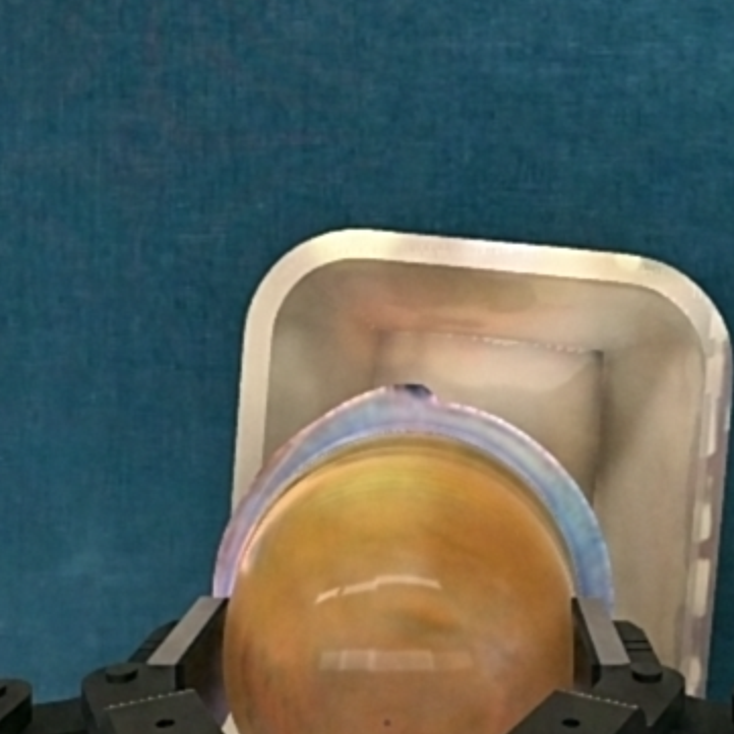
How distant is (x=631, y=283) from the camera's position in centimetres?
24.1

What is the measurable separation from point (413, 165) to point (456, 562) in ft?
0.509

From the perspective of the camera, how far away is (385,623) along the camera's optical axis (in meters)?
0.167

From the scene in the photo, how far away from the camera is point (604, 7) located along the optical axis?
0.283m

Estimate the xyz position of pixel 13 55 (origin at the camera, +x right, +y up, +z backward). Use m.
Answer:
(-0.109, 0.097, -0.309)

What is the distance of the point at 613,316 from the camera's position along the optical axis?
263 mm

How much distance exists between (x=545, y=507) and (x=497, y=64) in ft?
0.476

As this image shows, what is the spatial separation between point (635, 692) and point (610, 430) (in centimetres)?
14.4

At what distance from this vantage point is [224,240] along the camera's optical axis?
306 mm

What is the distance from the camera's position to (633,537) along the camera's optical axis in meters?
0.273

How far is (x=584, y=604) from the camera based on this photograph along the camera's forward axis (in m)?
0.191

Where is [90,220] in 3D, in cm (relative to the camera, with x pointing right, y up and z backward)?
(-8.5, 4.6, -31.1)

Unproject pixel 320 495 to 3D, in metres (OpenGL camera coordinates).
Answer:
(-0.009, -0.025, -0.193)

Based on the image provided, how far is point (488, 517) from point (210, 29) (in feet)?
0.620

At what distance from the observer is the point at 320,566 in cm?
17.6

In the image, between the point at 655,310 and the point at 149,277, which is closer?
the point at 655,310

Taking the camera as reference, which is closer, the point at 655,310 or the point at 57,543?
the point at 655,310

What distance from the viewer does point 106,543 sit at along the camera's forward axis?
0.321m

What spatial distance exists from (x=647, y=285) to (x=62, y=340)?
0.598 feet
